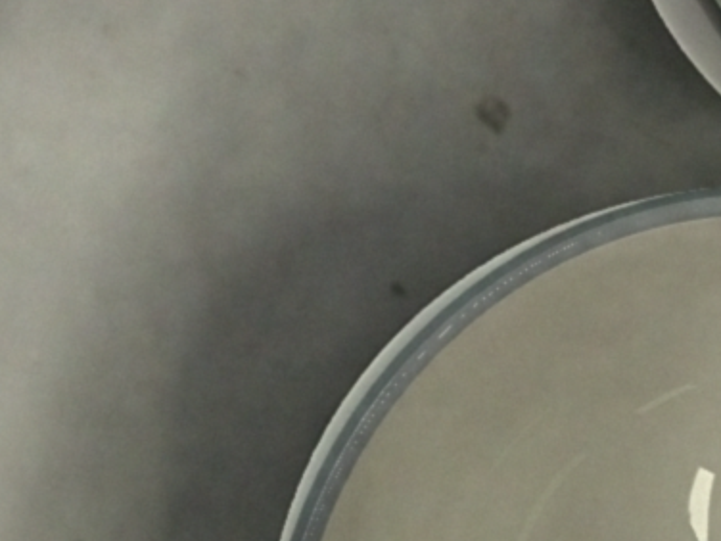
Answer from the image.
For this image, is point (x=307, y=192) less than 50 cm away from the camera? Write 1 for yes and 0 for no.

1

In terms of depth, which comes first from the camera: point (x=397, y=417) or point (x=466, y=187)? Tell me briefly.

Closer: point (x=397, y=417)

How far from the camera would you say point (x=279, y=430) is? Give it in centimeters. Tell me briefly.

About 21.0 cm.

